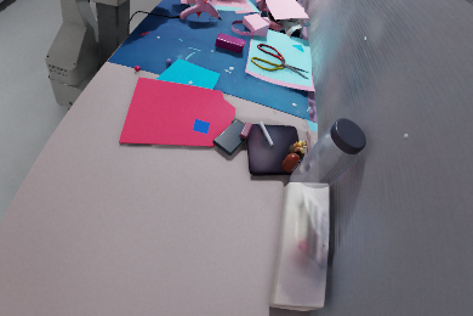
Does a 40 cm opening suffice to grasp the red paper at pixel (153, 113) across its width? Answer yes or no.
yes
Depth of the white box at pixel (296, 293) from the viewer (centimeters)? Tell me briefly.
About 37.6 cm from the camera.
